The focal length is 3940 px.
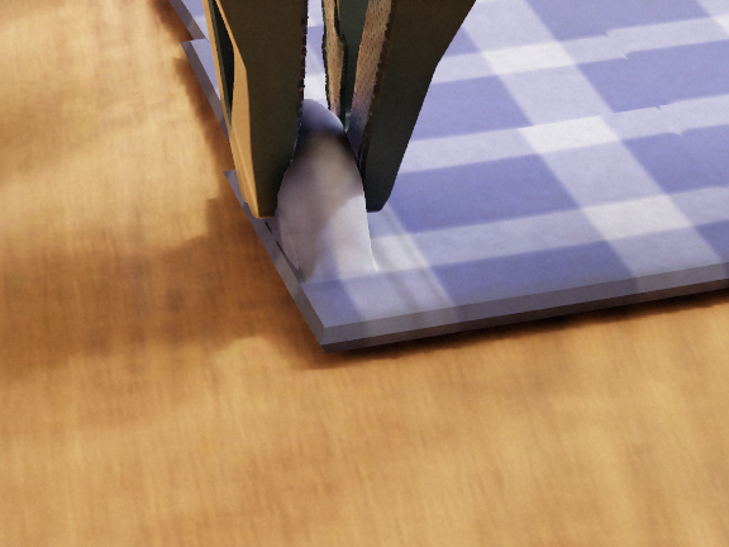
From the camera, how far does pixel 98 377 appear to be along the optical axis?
56.8 centimetres

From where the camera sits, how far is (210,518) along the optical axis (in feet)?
1.713

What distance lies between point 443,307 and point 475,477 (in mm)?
46

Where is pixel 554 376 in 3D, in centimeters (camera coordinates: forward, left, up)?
(55.7, -2.7, -1.5)

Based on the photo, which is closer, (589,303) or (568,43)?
(589,303)

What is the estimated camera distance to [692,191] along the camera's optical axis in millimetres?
603

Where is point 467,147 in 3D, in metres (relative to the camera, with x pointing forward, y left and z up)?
(0.628, -0.016, 0.020)

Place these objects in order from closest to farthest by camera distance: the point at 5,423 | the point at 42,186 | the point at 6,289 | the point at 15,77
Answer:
the point at 5,423, the point at 6,289, the point at 42,186, the point at 15,77

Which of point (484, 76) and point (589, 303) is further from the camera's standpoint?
point (484, 76)

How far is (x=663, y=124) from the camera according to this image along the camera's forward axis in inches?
24.84

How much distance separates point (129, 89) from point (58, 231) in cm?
6.6

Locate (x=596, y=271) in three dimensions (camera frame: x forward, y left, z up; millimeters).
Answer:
(577, -34, 0)

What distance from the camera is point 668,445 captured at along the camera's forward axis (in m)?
0.533

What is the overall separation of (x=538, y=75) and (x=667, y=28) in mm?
30

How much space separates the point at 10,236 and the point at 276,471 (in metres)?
0.104

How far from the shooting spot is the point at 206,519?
52.2 centimetres

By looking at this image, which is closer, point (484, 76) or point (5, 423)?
point (5, 423)

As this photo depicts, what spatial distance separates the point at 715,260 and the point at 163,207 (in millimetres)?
99

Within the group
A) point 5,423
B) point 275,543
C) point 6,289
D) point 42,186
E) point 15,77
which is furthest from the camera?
point 15,77

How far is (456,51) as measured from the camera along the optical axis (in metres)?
0.674

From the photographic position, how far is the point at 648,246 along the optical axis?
58.4 centimetres

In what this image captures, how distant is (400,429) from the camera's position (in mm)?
544

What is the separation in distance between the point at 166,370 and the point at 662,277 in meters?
0.074
